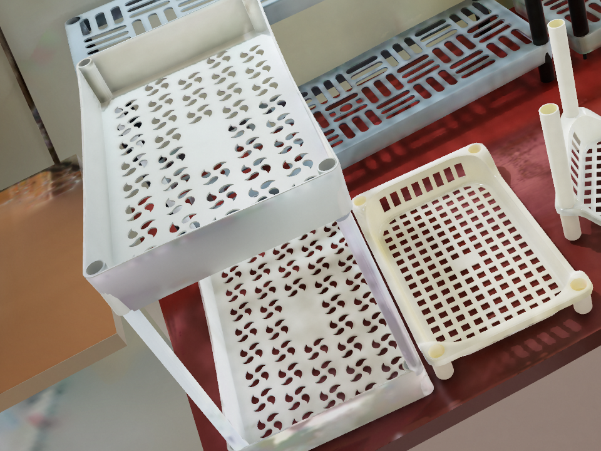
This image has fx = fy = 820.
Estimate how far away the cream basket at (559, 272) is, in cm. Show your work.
True span ≈ 18.6 cm
Edges: (391, 292), (537, 223)
Span in pixels = √((537 − 391)² + (292 − 223)²) = 161 px
Depth = focal length × true span / span in pixels = 820 × 18.6 / 161 = 94.7 cm
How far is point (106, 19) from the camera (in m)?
1.043
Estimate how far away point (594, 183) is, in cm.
97.5
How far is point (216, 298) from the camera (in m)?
1.036
